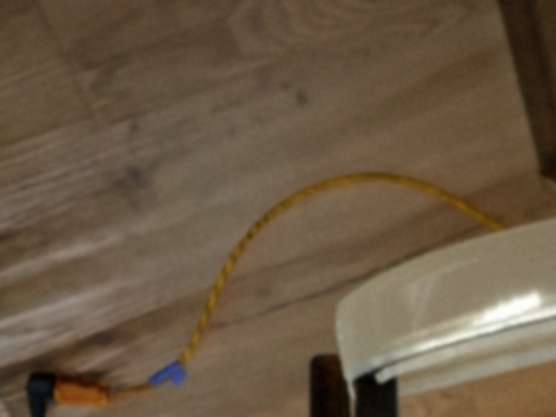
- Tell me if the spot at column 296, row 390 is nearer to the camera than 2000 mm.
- Yes
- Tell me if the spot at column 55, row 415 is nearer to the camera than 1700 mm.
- Yes
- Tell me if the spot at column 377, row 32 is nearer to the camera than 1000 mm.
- Yes
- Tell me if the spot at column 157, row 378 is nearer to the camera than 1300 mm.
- Yes
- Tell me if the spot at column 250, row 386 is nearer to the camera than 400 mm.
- No
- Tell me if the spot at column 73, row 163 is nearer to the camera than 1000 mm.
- Yes
